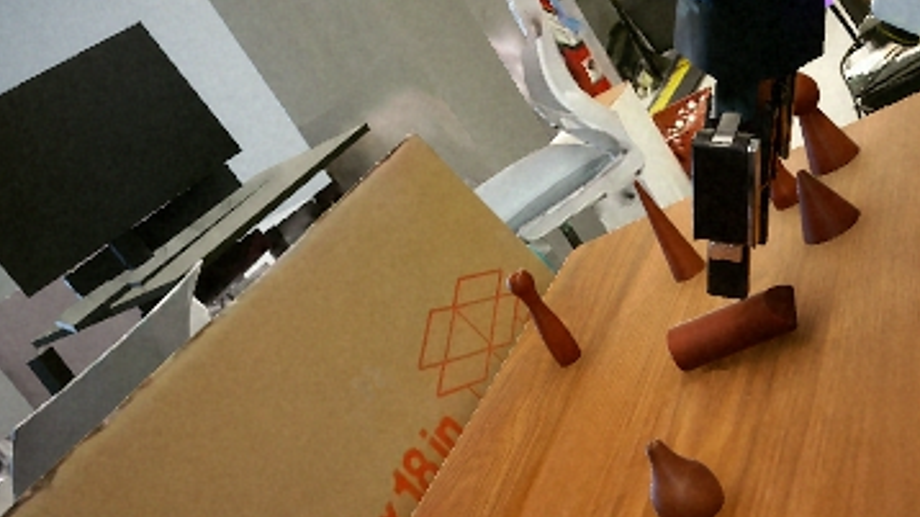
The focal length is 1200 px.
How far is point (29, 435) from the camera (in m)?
1.538
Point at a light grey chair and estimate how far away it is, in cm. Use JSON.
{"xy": [574, 178], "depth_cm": 256.6}
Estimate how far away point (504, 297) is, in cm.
94.5
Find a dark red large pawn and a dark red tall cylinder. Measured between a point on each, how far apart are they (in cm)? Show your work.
Dark red large pawn: pixel (823, 137), depth ≈ 84.1 cm
Dark red tall cylinder: pixel (733, 333), depth ≈ 65.6 cm
Offset in the image plane ≈ 13.8 cm
Depth offset = 84.1 − 65.6 = 18.5 cm
Straight-line distance = √(offset in the image plane² + depth offset²) = √(13.8² + 18.5²) = 23.1 cm
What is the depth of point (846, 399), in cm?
56.5
